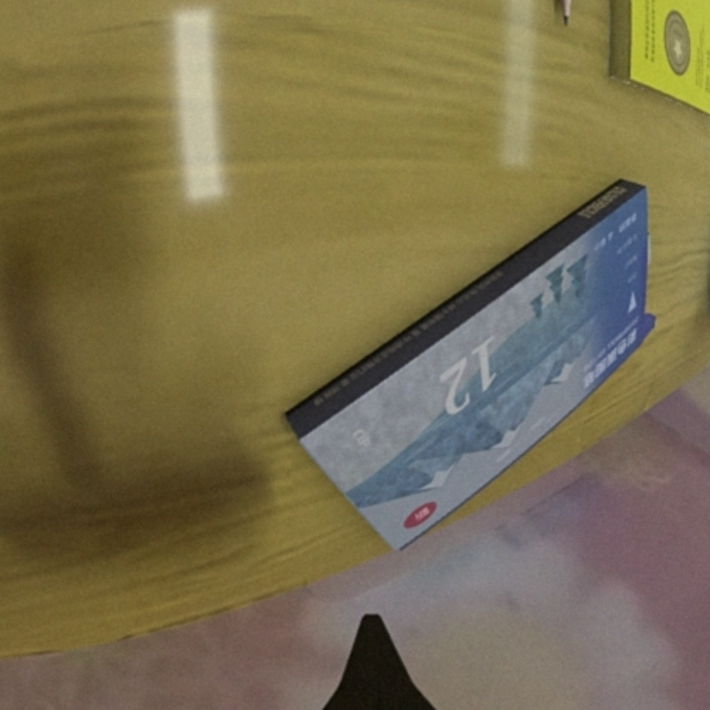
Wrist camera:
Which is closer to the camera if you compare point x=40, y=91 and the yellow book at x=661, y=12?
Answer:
Point x=40, y=91 sits closer.
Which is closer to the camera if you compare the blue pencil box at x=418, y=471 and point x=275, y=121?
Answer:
Point x=275, y=121 sits closer.
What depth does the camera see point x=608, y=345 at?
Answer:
About 20.3 cm from the camera.
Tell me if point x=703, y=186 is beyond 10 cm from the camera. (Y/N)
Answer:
Y
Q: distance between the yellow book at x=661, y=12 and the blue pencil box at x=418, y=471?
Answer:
~23.8 cm
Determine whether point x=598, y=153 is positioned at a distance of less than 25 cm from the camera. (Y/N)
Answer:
Y
